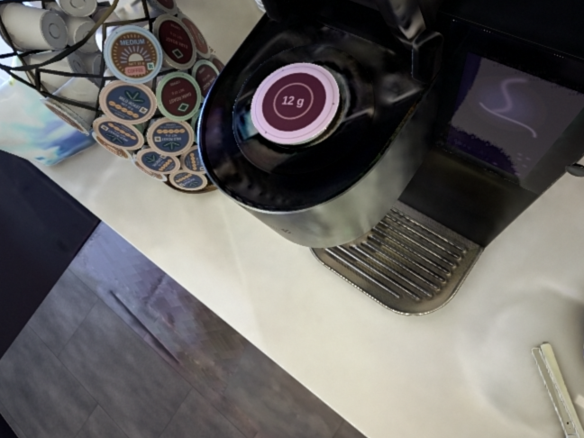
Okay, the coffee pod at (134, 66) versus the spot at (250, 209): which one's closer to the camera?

spot at (250, 209)

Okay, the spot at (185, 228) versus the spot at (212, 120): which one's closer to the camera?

spot at (212, 120)

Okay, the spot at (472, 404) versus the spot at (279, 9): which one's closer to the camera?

spot at (279, 9)

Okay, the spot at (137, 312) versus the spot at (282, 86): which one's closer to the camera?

spot at (282, 86)

